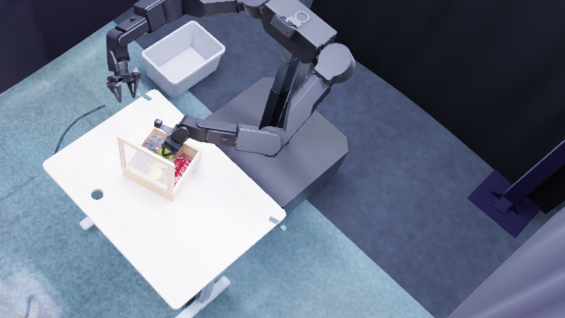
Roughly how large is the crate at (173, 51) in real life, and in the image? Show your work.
Actual span ≈ 42.1 cm
Edge pixels: (151, 79), (213, 37)
Span in the image = √((213 - 151)² + (79 - 37)²) = 75 px
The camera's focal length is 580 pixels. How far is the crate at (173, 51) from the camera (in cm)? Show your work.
Depth = focal length × actual span / span in the image = 580 × 42.1 / 75 = 325.6 cm
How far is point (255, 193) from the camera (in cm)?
234.5
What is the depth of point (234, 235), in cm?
225.2
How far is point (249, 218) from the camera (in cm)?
229.3
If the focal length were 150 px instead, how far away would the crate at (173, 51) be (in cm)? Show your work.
Depth = focal length × actual span / span in the image = 150 × 42.1 / 75 = 84.2 cm
